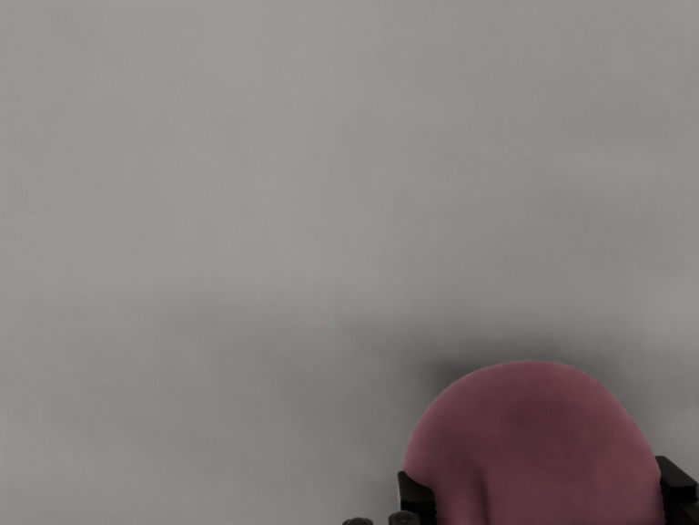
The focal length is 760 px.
Q: How long would a straight line from point (35, 202) to point (47, 220) be? I need it in centimeters.
A: 0.8 centimetres
Q: Report the depth value at point (295, 267). I need it in centimeters.
A: 25.7 centimetres
Q: Which one is closer to the lens, point (612, 25) or point (35, 202), in this image?
A: point (612, 25)
Q: How far does point (21, 521) lie from the point of view of this shot? I need it in centimeters.
A: 31.9 centimetres
Q: How far are point (157, 460) and point (612, 25) from each other? I need it in centimeters.
A: 21.9 centimetres
Q: 50 centimetres: is point (157, 460) farther than that from the camera? Yes or no?
A: no
Q: Can you estimate how far point (453, 231) is from point (295, 267)? I need it in centimeters.
A: 5.6 centimetres
